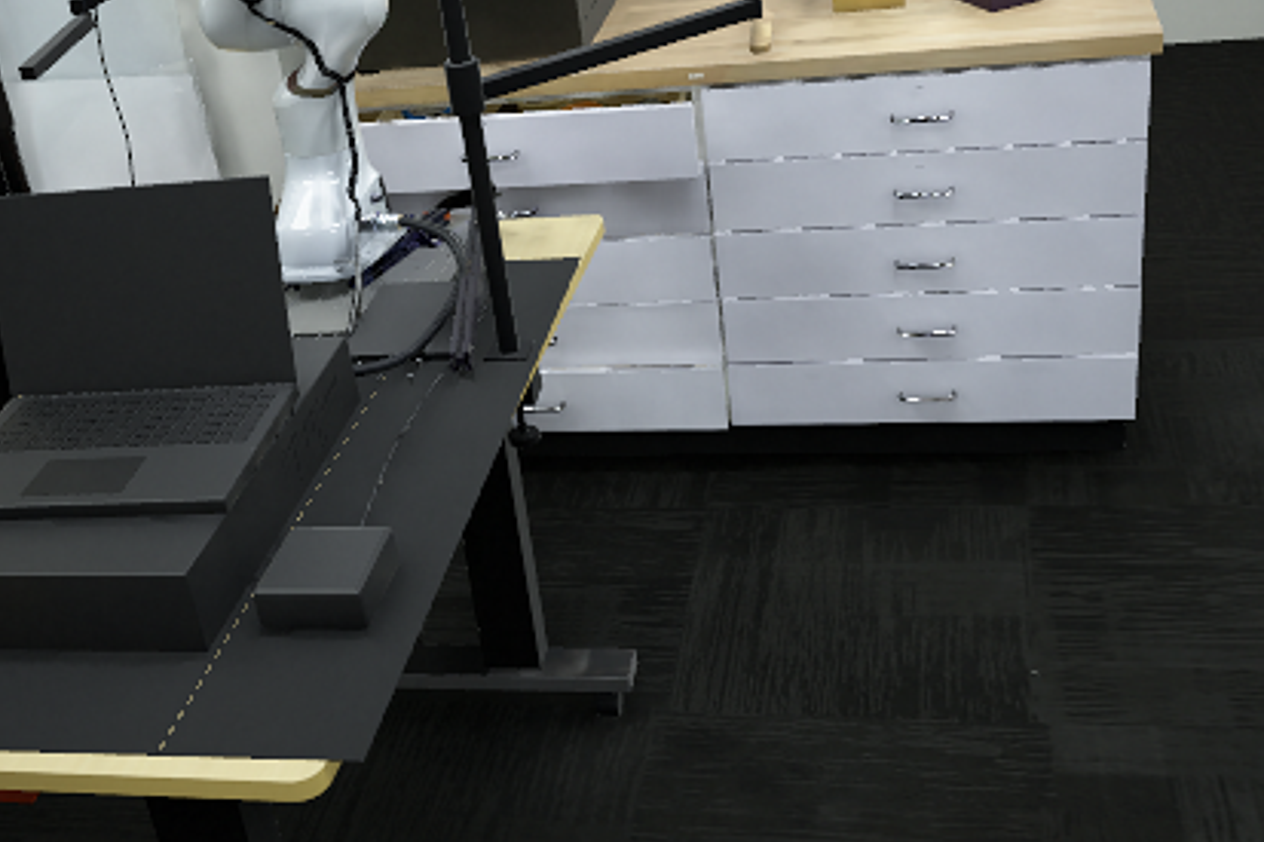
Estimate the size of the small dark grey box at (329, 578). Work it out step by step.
Physical size: about 12.0 cm
Edges: (263, 578), (390, 578)
Apparent size = 390 - 263 = 127 px
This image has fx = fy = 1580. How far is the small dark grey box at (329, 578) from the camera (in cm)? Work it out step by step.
Distance from the camera = focal length * physical size / apparent size = 1580 * 12.0 / 127 = 149.3 cm
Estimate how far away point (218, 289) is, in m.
1.695
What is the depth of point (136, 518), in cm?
153.4
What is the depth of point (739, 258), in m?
3.009
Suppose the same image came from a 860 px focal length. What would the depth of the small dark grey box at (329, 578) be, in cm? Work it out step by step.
Distance from the camera = focal length * physical size / apparent size = 860 * 12.0 / 127 = 81.3 cm
